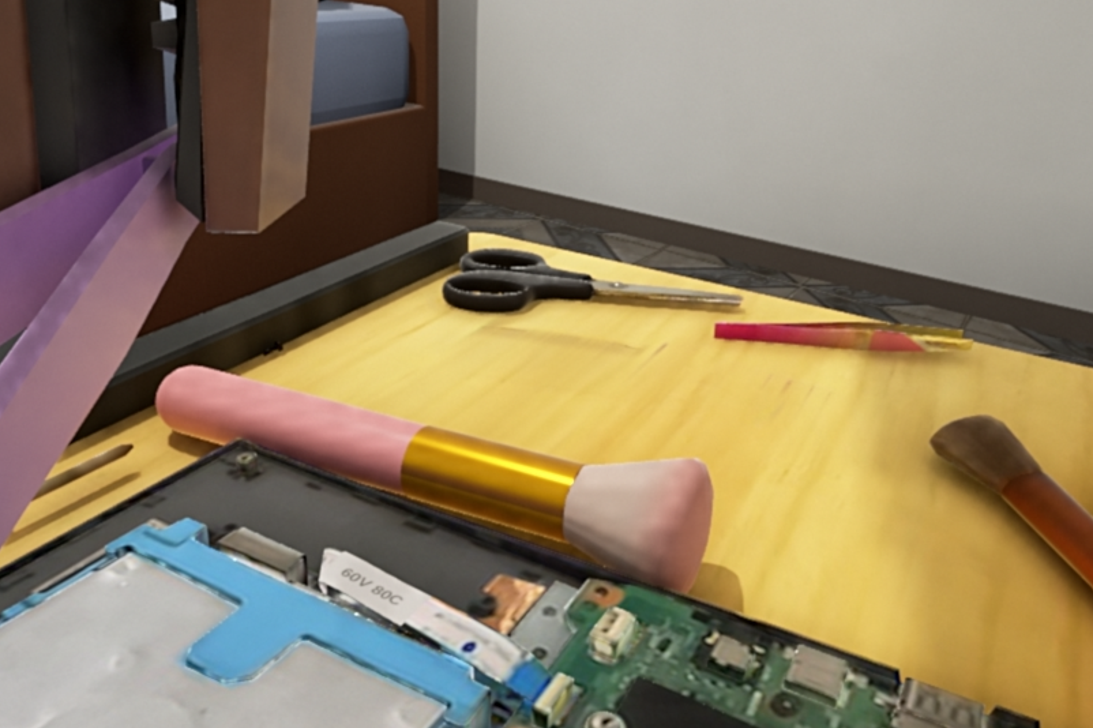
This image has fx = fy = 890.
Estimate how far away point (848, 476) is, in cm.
22.5
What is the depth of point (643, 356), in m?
0.284
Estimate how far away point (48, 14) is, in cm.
7.2
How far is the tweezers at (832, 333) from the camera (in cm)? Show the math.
True size ≈ 8.5 cm
Endpoints: (714, 328), (972, 341)
Apparent size = sqrt((972 - 714)^2 + (341 - 328)^2) = 258 px
Distance from the camera = focal length * true size / apparent size = 890 * 8.5 / 258 = 29.3 cm
